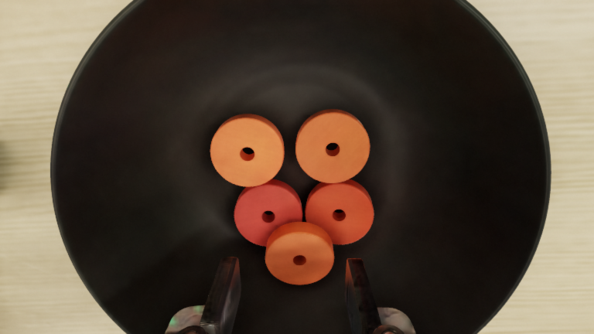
From the viewpoint of this shot, is the point at (107, 225) under 250mm away?
a. No
b. Yes
Answer: b
How far is the orange ring near (295, 246) from where the picture was taken?
a. 76mm
b. 35mm
c. 165mm
d. 16mm
Answer: c
Quick one: the point at (331, 18) or the red disc near (360, 206), which is farther out from the camera?
a. the red disc near (360, 206)
b. the point at (331, 18)
Answer: a
